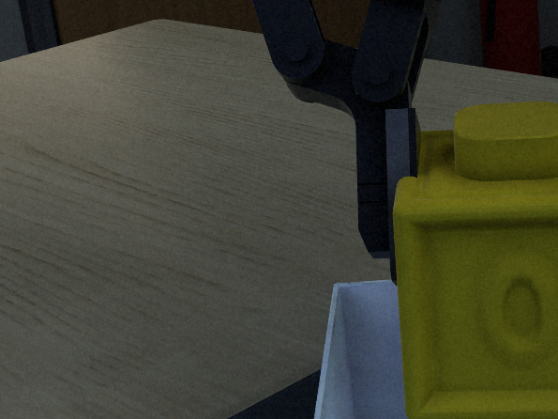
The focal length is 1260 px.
Operator: Checking: how far is the yellow block at (528,235) from my camera right now? No need to be exact. Answer in a sentence.
Robot: The camera depth at the yellow block at (528,235) is 26 centimeters.
Operator: is point (173,96) further away than 94 centimeters from cam
(Y/N)
Robot: N.
Operator: Say how far point (362,234) is from the yellow block at (528,235). No need to be exact. Answer in a sentence.
Robot: Point (362,234) and the yellow block at (528,235) sit about 4 centimeters from each other.
Operator: So which is further, point (434,189) or point (133,411)? Answer in a sentence.
Robot: Between point (133,411) and point (434,189), the one that lies farther from the camera is point (133,411).
Operator: Ranking point (250,145) and point (384,119) by distance from the camera, which comes out farther? Answer in a sentence.
Robot: Comparing point (384,119) and point (250,145), the more distant object is point (250,145).
Operator: How far from the camera would you say point (253,133) is? No need to be exact. Answer in a sentence.
Robot: Point (253,133) appears at a camera distance of 63 centimeters.
Operator: Given 21 centimeters, is point (362,234) nearer the camera than that? (Y/N)
Robot: N.
Operator: In three-dimensional space, how far apart are point (133,411) and point (434,189)? No need to be exact. Answer in a sentence.
Robot: The Euclidean distance from point (133,411) to point (434,189) measures 15 centimeters.
